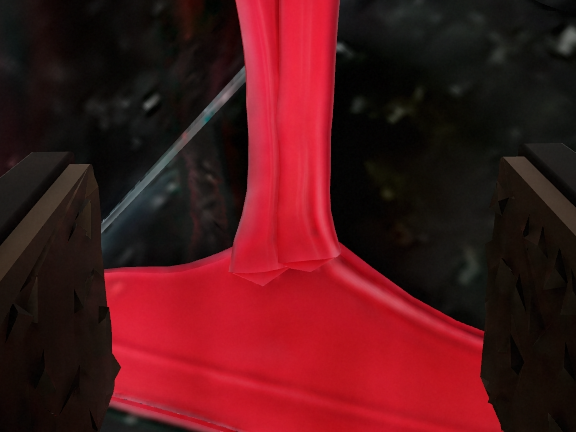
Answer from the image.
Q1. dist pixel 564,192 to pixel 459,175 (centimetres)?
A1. Estimated: 10.7 cm.

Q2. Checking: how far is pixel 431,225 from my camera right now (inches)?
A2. The depth is 6.7 in.

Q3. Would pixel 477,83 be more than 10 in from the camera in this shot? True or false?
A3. false

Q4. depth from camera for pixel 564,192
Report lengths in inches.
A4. It's 2.5 in away.

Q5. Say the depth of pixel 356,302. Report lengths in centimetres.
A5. The camera is 14.6 cm from pixel 356,302.

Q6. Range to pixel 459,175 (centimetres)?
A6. I'd estimate 17.1 cm.

